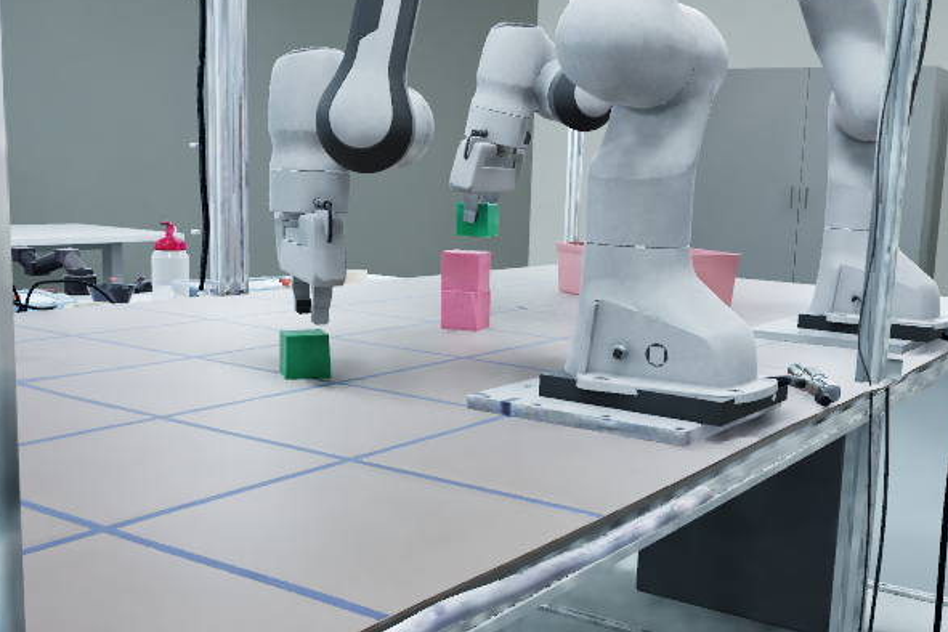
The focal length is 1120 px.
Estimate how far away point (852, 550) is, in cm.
144.1
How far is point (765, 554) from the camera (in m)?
2.433
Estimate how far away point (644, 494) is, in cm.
87.6
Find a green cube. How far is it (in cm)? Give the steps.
Position in the image: (295, 350)
Edge pixels: (303, 329), (305, 380)
Size in the image = √((305 - 303)² + (380 - 329)²) = 51 px
Actual size ≈ 6.0 cm
Depth = focal length × actual size / size in the image = 1120 × 6.0 / 51 = 131.8 cm
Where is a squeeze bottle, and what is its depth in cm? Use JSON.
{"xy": [177, 275], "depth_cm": 212.9}
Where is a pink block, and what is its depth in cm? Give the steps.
Position in the image: (470, 273)
Edge pixels: (441, 271), (490, 271)
Size in the image = 490 - 441 = 49 px
Actual size ≈ 7.8 cm
Depth = focal length × actual size / size in the image = 1120 × 7.8 / 49 = 178.3 cm
